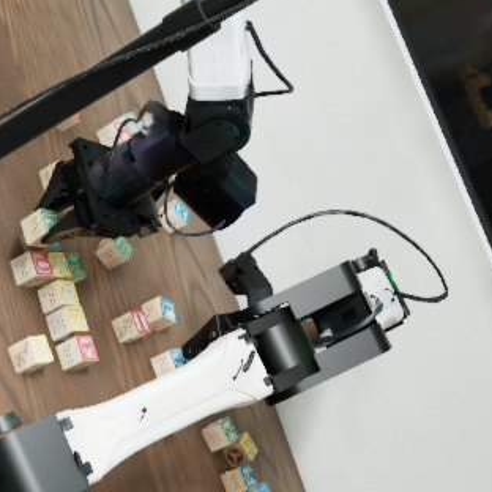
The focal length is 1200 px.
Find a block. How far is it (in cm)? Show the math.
Pixel: (26, 358)
Opposite edges: (12, 363), (48, 345)
Size in pixels = √((48 - 12)² + (363 - 345)²) = 40 px
Real size ≈ 4.2 cm
Distance from the camera = focal length × real size / size in pixels = 1200 × 4.2 / 40 = 126.0 cm
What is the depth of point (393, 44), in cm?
163.8
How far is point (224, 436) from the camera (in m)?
1.494
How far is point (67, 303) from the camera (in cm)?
133.2
